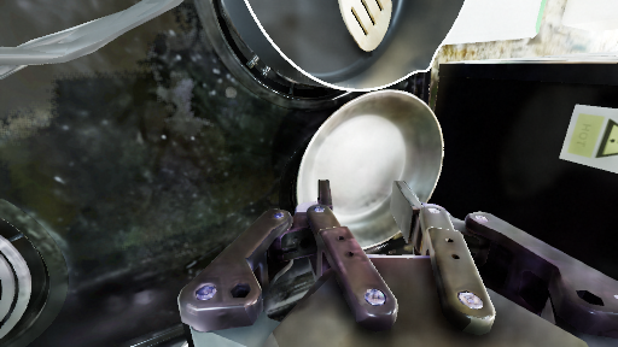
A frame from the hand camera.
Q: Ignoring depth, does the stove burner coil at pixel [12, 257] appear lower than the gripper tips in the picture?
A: Yes.
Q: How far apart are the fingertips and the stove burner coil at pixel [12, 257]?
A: 325 mm.
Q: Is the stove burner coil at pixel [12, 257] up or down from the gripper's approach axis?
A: Down.
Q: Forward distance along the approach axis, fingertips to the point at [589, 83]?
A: 119 mm.
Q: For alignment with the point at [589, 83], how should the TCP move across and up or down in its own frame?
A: Right by 236 mm; up by 62 mm.
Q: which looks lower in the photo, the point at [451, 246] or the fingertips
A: The point at [451, 246].
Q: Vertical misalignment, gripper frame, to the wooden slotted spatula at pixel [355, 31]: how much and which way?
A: Up by 111 mm.
